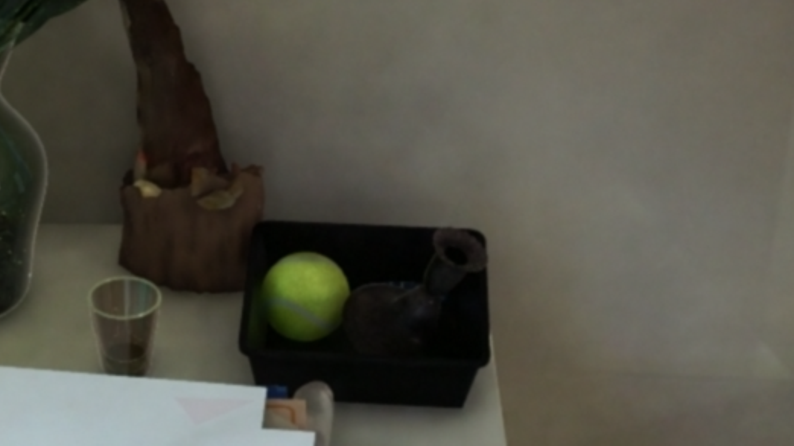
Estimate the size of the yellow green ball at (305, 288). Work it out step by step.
Actual span: about 6.4 cm
Endpoints: (291, 339), (316, 253)
Apparent span = sqrt((316 - 291)^2 + (339 - 253)^2) = 90 px
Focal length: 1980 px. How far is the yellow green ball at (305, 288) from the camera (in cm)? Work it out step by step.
Depth = focal length * actual span / apparent span = 1980 * 6.4 / 90 = 140.8 cm
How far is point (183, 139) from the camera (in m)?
1.452
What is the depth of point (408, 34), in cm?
146.2
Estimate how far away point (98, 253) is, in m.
1.555
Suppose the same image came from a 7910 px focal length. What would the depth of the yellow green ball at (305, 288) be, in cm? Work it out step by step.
Depth = focal length * actual span / apparent span = 7910 * 6.4 / 90 = 562.5 cm
